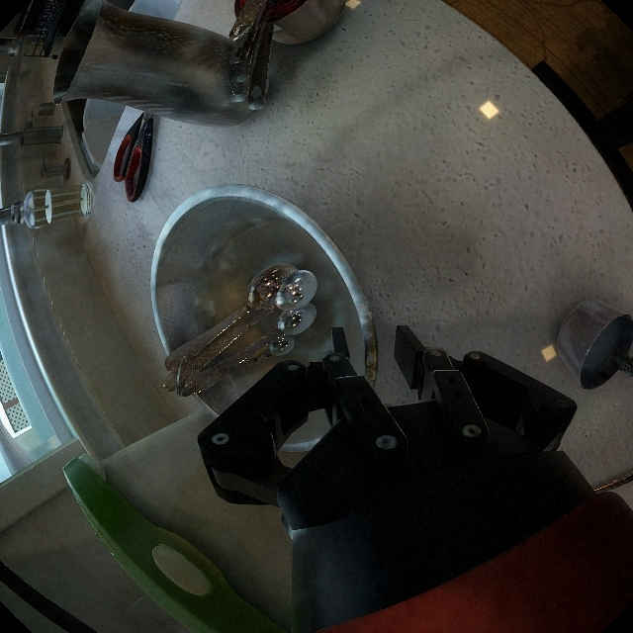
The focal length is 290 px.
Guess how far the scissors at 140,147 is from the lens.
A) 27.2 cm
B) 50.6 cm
A)

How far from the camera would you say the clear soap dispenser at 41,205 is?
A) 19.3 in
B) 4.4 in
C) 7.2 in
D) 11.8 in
D)

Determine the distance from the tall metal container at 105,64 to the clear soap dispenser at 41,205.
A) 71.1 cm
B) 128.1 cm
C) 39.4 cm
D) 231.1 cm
C)

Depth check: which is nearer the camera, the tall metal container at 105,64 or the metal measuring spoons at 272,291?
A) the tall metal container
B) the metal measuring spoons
A)

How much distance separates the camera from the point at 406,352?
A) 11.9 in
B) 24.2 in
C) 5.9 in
C)

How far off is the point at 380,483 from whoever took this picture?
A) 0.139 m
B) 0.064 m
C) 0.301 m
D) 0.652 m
B)

